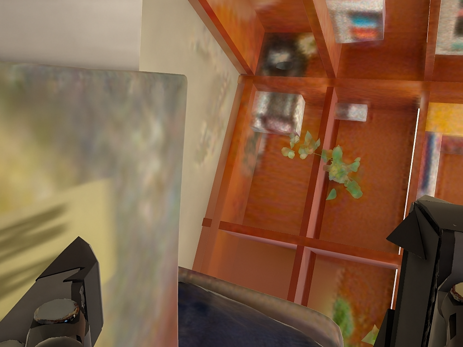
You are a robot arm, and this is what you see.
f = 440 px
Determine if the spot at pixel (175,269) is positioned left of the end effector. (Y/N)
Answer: Y
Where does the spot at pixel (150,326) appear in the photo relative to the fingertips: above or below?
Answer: below
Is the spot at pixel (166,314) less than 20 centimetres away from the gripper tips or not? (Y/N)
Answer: Y
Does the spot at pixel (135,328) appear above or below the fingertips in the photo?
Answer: below
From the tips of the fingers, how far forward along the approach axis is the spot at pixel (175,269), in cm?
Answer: roughly 9.4 centimetres
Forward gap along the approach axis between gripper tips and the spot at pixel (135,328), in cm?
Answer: roughly 5.7 centimetres
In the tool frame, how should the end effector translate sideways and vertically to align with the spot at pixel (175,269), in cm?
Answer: 3.5 centimetres left, 5.7 centimetres down
